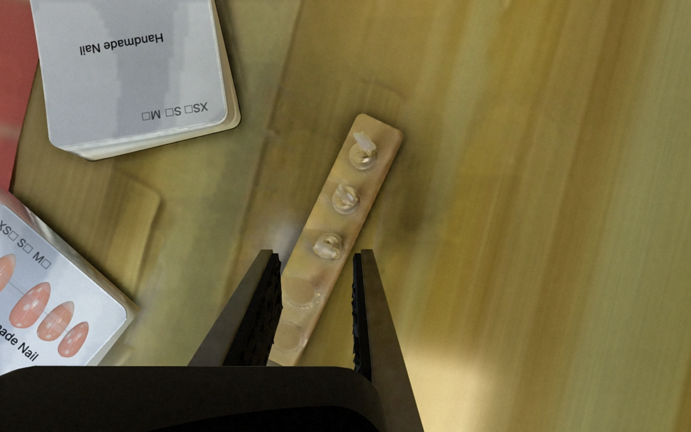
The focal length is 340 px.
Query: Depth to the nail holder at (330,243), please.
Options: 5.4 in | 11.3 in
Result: 5.4 in
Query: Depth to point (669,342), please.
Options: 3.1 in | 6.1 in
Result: 6.1 in
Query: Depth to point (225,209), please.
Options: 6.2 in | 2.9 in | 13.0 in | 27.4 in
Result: 6.2 in
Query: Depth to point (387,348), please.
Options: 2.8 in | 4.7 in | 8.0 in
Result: 2.8 in
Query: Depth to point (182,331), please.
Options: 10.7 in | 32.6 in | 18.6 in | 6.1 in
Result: 6.1 in
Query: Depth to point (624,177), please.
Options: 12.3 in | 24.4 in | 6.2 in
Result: 6.2 in
